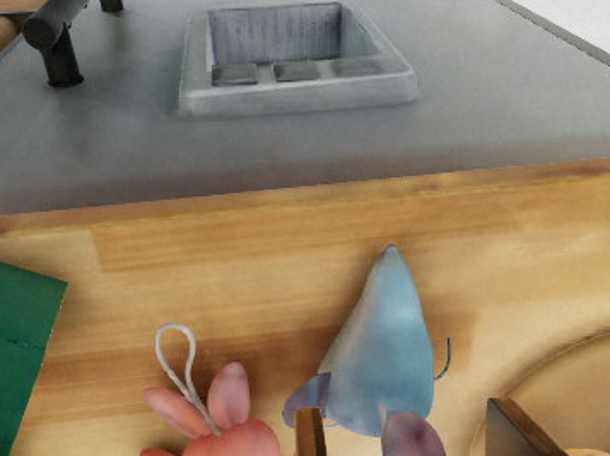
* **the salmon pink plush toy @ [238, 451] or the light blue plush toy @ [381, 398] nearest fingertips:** The light blue plush toy
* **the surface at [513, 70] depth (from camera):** 29.8 centimeters
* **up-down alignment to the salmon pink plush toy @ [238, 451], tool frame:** 1.8 centimeters down
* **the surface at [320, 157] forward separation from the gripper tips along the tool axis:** 7.4 centimeters
